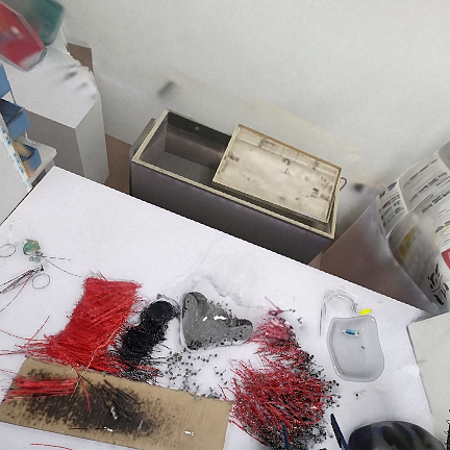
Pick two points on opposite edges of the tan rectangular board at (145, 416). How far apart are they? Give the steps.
Physical size ≈ 41.9 cm
Edge pixels: (9, 387), (228, 434)
Size in pixels = sqrt((228 - 9)^2 + (434 - 387)^2) = 224 px
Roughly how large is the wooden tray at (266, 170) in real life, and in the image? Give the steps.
Physical size ≈ 43.1 cm
Edge pixels: (224, 153), (334, 193)
Size in pixels = sqrt((334 - 224)^2 + (193 - 153)^2) = 117 px
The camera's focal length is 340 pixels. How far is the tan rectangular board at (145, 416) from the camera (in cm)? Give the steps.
Depth = focal length * physical size / size in pixels = 340 * 41.9 / 224 = 63.6 cm
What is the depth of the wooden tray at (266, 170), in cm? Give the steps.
Depth = focal length * physical size / size in pixels = 340 * 43.1 / 117 = 125.2 cm
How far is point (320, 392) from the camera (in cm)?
78.2
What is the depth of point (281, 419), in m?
0.71
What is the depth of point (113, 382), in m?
0.67
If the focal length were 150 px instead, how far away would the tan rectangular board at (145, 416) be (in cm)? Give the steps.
Depth = focal length * physical size / size in pixels = 150 * 41.9 / 224 = 28.1 cm
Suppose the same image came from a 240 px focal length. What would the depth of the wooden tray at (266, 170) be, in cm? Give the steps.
Depth = focal length * physical size / size in pixels = 240 * 43.1 / 117 = 88.4 cm
